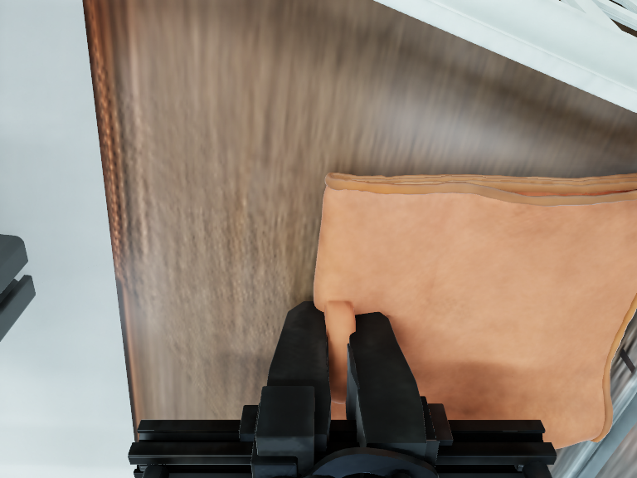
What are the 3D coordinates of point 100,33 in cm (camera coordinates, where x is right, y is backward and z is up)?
(-5.0, -10.8, 4.7)

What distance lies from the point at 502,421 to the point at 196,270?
0.309ft

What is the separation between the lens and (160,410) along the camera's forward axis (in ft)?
0.582

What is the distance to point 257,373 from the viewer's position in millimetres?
169

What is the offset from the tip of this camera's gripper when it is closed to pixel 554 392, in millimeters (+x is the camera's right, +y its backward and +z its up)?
(75, -10, -23)

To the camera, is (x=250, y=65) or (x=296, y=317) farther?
(x=296, y=317)

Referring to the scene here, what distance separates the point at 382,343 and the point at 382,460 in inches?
1.34

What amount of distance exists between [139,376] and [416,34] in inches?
5.59

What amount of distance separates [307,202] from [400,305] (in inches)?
1.61

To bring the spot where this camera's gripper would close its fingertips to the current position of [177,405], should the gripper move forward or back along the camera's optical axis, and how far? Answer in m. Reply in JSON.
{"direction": "forward", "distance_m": 0.025}

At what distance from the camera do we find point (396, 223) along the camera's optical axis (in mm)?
125

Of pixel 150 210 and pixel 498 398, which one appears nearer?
pixel 150 210

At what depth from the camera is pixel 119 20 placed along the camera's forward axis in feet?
0.350

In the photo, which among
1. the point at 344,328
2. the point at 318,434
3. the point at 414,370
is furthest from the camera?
the point at 414,370

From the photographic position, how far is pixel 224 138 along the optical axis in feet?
0.401

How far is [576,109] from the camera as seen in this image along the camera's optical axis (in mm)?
121

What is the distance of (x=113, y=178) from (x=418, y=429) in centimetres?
10.0

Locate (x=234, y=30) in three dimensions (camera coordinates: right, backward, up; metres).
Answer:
(-0.020, -0.109, 0.048)

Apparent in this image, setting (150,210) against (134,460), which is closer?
(134,460)

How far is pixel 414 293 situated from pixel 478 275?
2.0 centimetres

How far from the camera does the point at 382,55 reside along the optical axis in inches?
4.44

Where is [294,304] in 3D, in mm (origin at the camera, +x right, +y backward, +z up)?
(-8, -152, -21)

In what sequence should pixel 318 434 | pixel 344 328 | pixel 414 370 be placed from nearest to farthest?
pixel 318 434 → pixel 344 328 → pixel 414 370

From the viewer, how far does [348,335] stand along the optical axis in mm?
129

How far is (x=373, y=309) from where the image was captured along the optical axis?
13.8 centimetres

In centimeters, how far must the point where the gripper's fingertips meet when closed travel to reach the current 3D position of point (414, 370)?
3.1

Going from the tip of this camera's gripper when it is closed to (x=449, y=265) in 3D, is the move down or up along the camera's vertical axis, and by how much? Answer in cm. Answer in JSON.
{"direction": "up", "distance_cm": 2.2}
